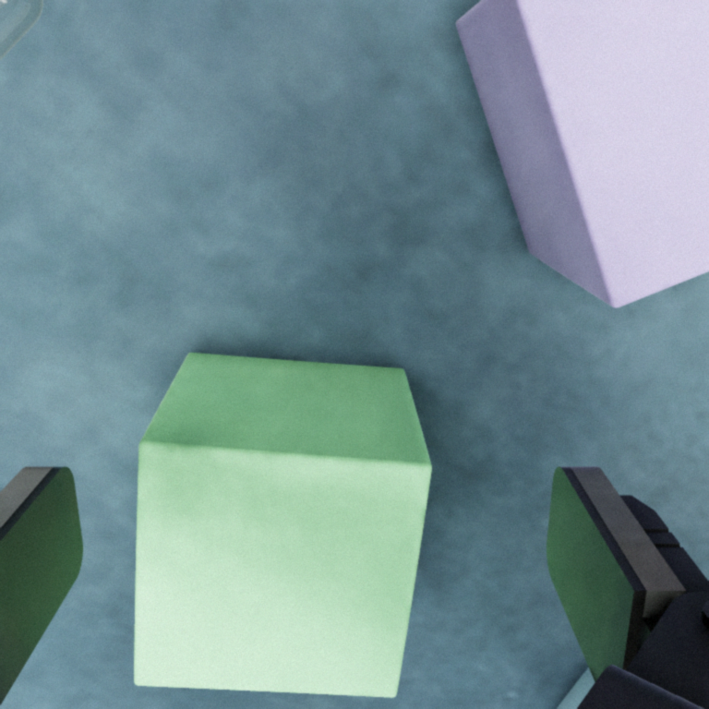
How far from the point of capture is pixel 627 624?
93 mm

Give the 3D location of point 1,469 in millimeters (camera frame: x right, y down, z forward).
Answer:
(-120, 39, 241)

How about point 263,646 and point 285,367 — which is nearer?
point 263,646

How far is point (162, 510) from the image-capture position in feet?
0.555

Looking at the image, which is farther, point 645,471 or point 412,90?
point 645,471

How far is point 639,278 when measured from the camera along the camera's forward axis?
0.151m

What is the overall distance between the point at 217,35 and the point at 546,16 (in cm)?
10.0

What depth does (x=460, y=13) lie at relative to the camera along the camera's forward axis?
0.643ft

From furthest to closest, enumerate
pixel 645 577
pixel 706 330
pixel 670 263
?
pixel 706 330, pixel 670 263, pixel 645 577

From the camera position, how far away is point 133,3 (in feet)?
0.635

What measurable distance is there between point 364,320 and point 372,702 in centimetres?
15.7

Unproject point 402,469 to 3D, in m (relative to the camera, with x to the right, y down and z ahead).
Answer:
(0.011, 0.027, 0.167)

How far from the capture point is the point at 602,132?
5.53 inches

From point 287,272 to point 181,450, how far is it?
0.248 ft

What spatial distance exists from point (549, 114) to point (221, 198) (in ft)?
0.346

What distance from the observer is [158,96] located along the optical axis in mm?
202

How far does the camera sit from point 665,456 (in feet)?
0.804
